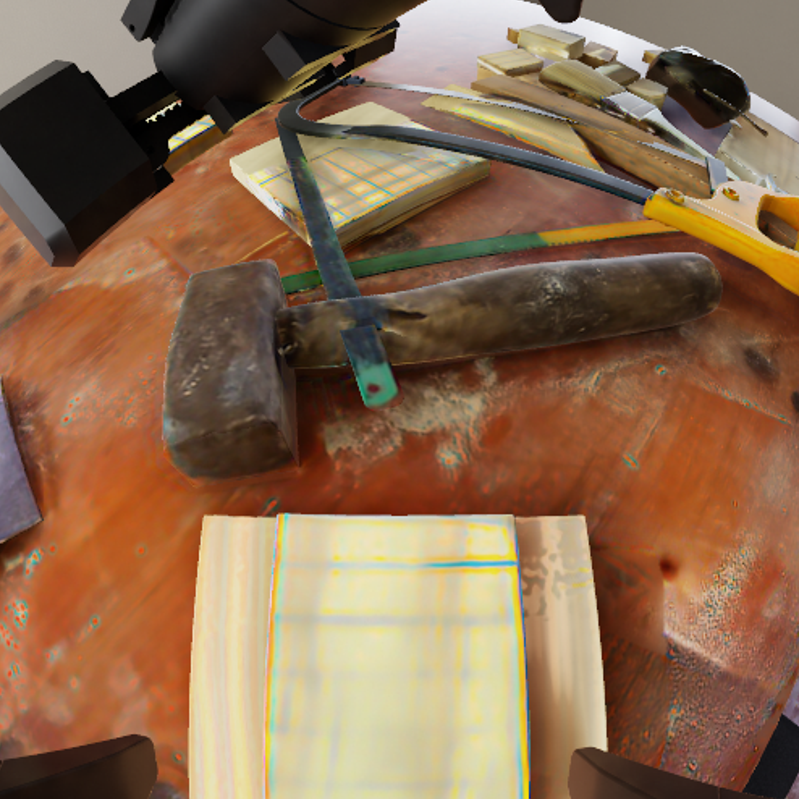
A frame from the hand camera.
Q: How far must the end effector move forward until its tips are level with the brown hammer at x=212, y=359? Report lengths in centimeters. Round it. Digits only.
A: 7
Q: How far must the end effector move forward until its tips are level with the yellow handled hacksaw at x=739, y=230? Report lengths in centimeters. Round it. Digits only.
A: 10
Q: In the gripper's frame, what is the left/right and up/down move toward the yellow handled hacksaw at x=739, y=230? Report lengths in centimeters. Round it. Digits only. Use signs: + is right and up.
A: (19, 19)
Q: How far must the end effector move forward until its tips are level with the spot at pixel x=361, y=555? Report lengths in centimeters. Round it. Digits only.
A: 6
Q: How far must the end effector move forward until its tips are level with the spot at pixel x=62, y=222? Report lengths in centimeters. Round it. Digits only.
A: 1
